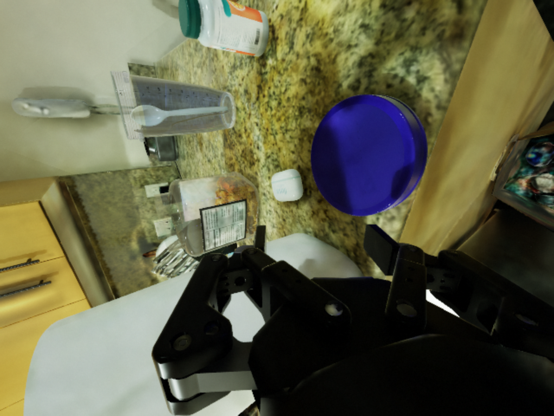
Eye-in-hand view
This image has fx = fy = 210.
Q1. Check which of the clear container seen at (192, 104) and the spot at pixel (286, 117) is farther from the camera.
A1. clear container seen at (192, 104)

Q2. is the pill bottle seen at (241, 35) behind the spot at pixel (222, 59) depth-wise
True or false?
A2. False

Q3. Which one is farther, camera-wise: the spot at pixel (513, 316) or the clear jar seen at (225, 216)?
A3. clear jar seen at (225, 216)

Q4. Estimate how far from the lens the spot at pixel (183, 341) is. Give it in meters.
A4. 0.065

Q5. how far away is the spot at pixel (163, 317) from the camera in this shot
Give it in meters.
A5. 0.184

Q6. Is the spot at pixel (260, 379) more than 0.1 metres from where the picture was taken? True or false?
A6. False

Q7. How far does the camera sit from the spot at pixel (538, 220)? Give it in meters.
A7. 0.534

